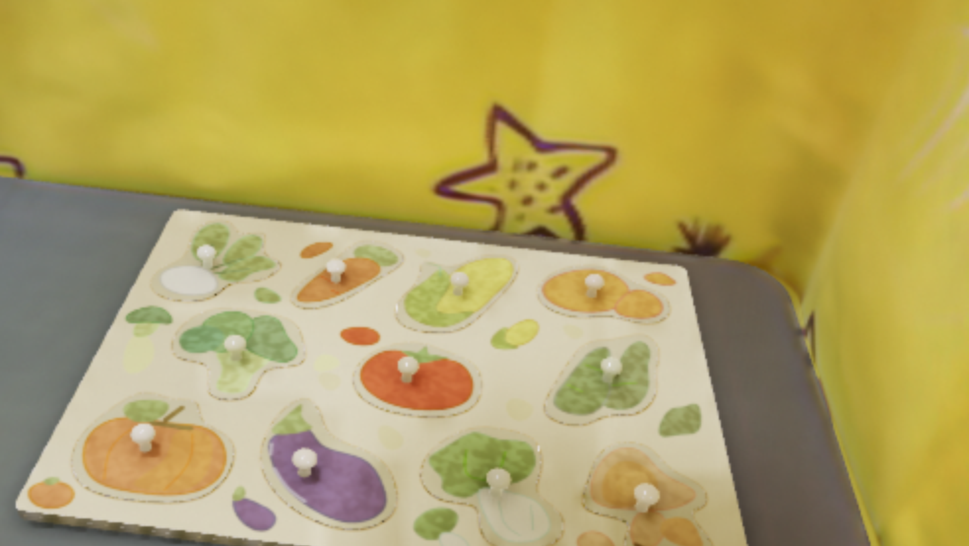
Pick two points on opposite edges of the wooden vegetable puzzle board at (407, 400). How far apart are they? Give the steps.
Actual size ~ 29.6 cm
Edge pixels: (91, 362), (722, 438)
Apparent size = sqrt((722 - 91)**2 + (438 - 362)**2) = 636 px
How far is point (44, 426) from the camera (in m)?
0.403
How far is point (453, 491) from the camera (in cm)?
38.0
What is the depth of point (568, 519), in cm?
37.3
